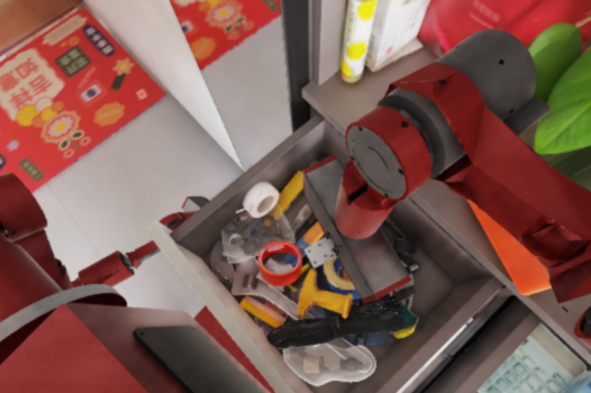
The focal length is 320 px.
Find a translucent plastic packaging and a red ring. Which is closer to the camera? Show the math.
Translucent plastic packaging: pixel (307, 366), depth ≈ 45.8 cm
Red ring: pixel (264, 254), depth ≈ 51.5 cm
Depths: 45.8 < 51.5
Closer to the camera: translucent plastic packaging
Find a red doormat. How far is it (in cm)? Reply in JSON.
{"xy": [72, 116], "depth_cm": 159.8}
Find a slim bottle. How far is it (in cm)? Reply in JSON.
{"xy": [355, 14], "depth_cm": 35.8}
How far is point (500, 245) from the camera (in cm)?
37.3
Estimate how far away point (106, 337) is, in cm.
26.7
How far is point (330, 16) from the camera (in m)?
0.366
